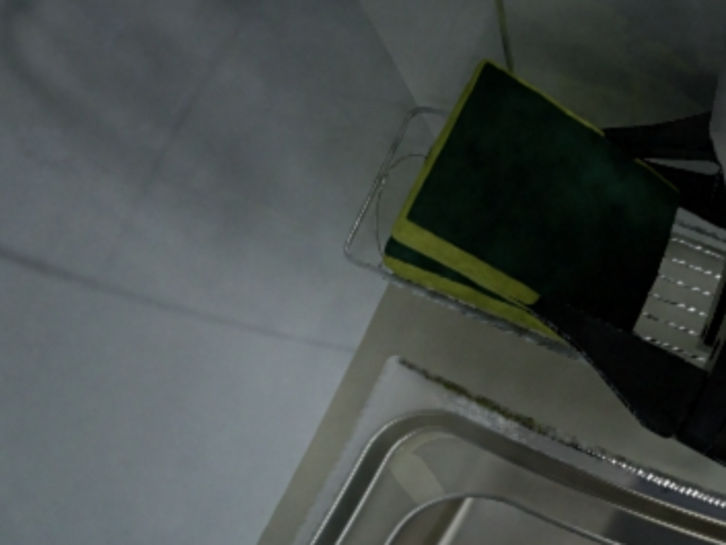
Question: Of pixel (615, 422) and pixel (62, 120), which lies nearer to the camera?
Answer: Pretty sure it's pixel (62, 120).

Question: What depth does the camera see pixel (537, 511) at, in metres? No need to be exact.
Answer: 0.23 m or so.

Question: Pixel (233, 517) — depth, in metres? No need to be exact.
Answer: Depth: 0.24 m.

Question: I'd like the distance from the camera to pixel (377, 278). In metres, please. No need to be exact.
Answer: 0.28 m, roughly.

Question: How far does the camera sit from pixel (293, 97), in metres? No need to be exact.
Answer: Roughly 0.16 m.

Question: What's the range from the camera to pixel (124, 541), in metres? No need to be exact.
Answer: It's roughly 0.16 m from the lens.

